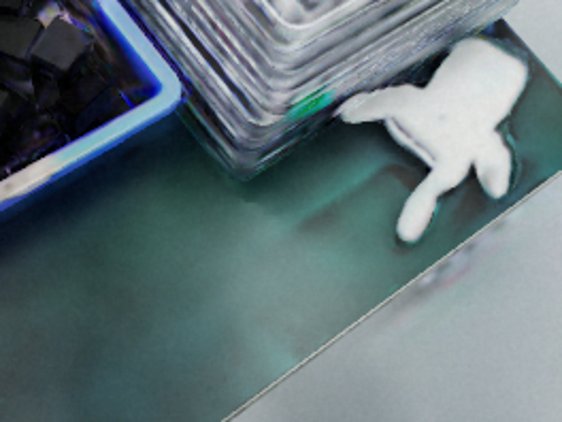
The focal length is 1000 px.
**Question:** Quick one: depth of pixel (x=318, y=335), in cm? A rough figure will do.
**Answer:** 82

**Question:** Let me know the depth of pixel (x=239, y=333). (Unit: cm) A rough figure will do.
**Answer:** 81

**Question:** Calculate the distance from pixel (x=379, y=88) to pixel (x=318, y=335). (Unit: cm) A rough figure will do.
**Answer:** 22

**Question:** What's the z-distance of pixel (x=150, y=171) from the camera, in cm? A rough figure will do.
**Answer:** 86

